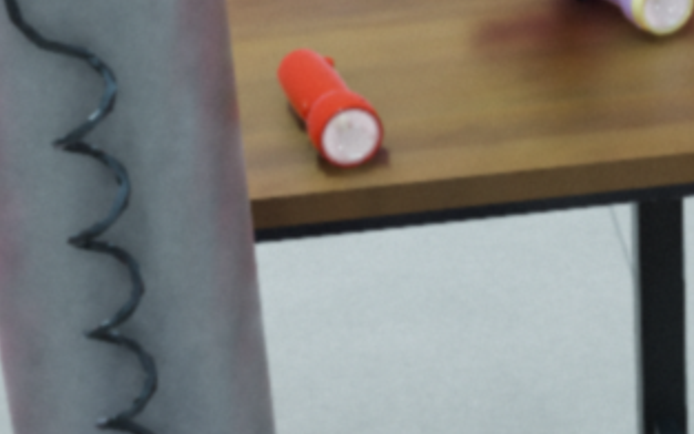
measured depth of the surface at (34, 346) (feet) = 5
distance from camera to the surface at (457, 96) (feet) = 6
depth at the surface at (227, 233) (feet) = 5
